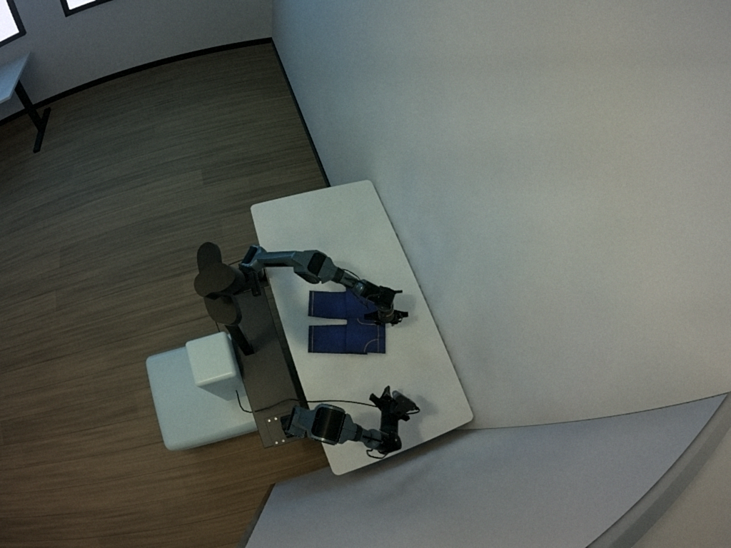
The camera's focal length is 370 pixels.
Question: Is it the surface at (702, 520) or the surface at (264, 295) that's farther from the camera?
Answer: the surface at (264, 295)

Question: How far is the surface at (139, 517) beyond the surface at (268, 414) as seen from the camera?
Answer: 28 centimetres

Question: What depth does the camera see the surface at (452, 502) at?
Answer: 66 centimetres

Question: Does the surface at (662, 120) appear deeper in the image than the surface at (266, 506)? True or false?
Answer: false

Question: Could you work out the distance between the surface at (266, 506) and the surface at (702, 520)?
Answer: 138 centimetres

